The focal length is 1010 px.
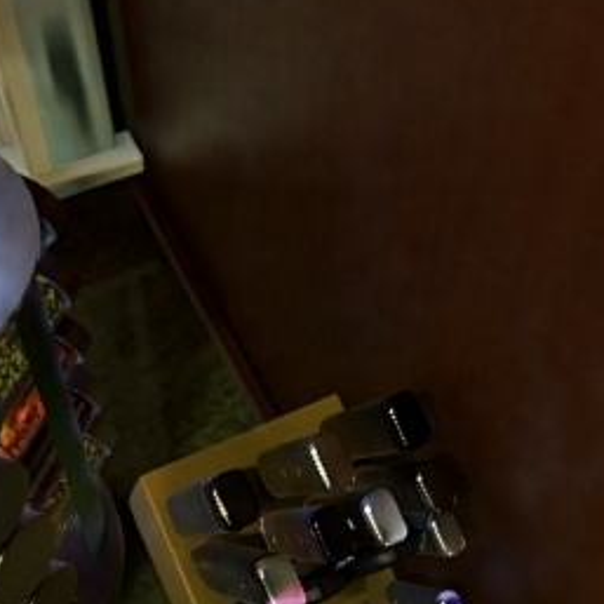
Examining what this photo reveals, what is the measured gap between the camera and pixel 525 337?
34.6 centimetres

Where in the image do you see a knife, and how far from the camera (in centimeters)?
(400, 426), 41.8 centimeters

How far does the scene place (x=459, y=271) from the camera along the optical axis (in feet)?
1.23

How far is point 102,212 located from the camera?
88.2cm

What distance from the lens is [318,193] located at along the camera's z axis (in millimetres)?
490

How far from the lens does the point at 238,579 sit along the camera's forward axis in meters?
0.42

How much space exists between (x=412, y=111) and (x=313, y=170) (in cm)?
12.8

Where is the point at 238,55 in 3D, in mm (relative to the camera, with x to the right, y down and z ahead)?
(-32, -128, 522)

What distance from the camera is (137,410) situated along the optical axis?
0.78 m

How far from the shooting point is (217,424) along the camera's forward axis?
0.77 m

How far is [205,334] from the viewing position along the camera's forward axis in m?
0.81

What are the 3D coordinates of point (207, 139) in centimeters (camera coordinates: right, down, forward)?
(-5.8, -10.3, 64.4)
